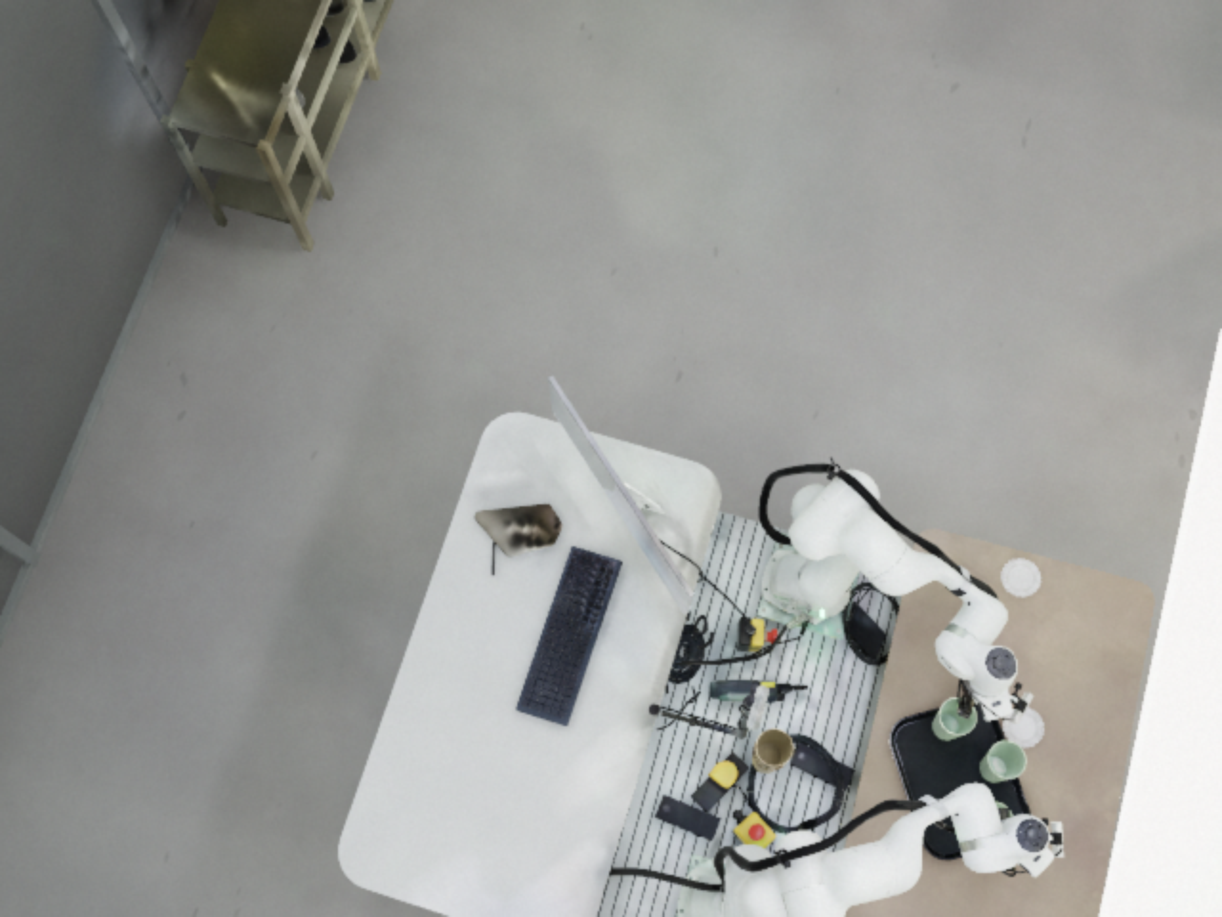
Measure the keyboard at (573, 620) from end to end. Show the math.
True size ≈ 43.5 cm
Edge pixels: (541, 718), (596, 554)
Size in the image = √((596 − 541)² + (718 − 554)²) = 173 px
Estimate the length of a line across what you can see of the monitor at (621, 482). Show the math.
True size ≈ 60.9 cm
Edge pixels: (552, 376), (694, 595)
Size in the image = √((694 − 552)² + (595 − 376)²) = 261 px
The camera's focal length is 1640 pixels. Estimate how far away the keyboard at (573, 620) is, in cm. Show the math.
Distance from the camera = focal length × true size ÷ size in the image = 1640 × 43.5 ÷ 173 = 412.4 cm
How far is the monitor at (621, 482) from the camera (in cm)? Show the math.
Distance from the camera = focal length × true size ÷ size in the image = 1640 × 60.9 ÷ 261 = 382.7 cm
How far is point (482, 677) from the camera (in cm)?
408.3
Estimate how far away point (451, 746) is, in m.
4.032
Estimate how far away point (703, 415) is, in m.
5.149
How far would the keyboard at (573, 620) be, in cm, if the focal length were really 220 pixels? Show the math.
Distance from the camera = focal length × true size ÷ size in the image = 220 × 43.5 ÷ 173 = 55.3 cm
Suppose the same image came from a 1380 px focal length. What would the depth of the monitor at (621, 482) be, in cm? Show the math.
Distance from the camera = focal length × true size ÷ size in the image = 1380 × 60.9 ÷ 261 = 322.0 cm
